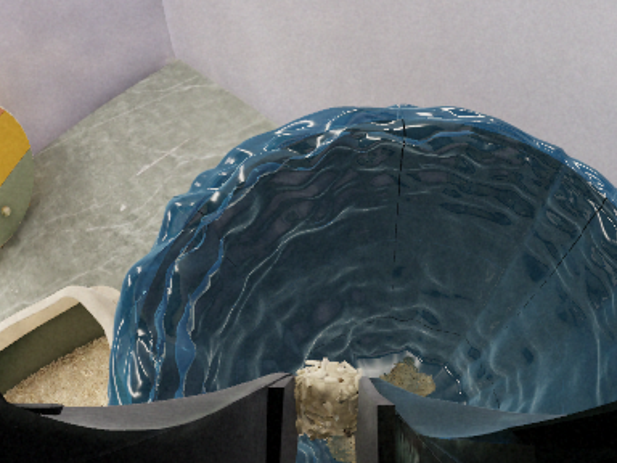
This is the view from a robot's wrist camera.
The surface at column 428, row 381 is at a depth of 34 cm.
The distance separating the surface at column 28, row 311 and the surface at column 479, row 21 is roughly 49 cm.
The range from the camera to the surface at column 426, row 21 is 28 cm.
